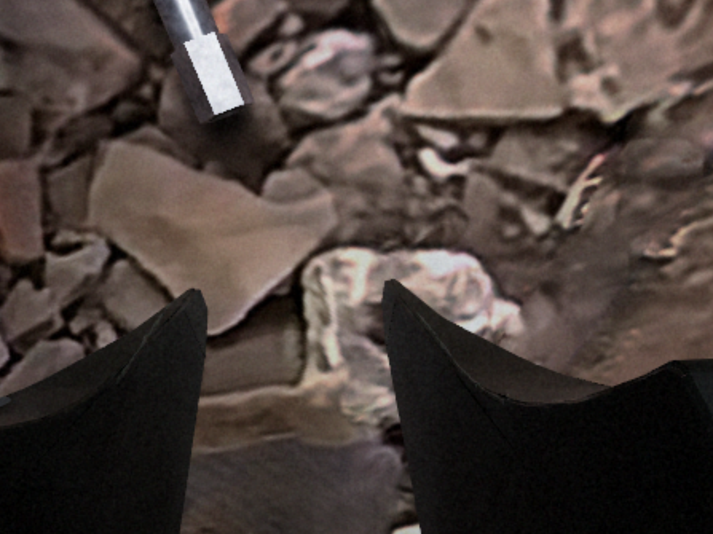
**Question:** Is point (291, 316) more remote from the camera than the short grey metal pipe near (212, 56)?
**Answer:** yes

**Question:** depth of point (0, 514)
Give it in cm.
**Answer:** approx. 5.5 centimeters

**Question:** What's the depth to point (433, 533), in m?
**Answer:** approx. 0.108 meters

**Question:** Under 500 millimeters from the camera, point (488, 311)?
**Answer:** yes

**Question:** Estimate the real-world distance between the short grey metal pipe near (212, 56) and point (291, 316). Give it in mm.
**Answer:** approx. 90 millimeters

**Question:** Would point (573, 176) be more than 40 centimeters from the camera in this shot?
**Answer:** no

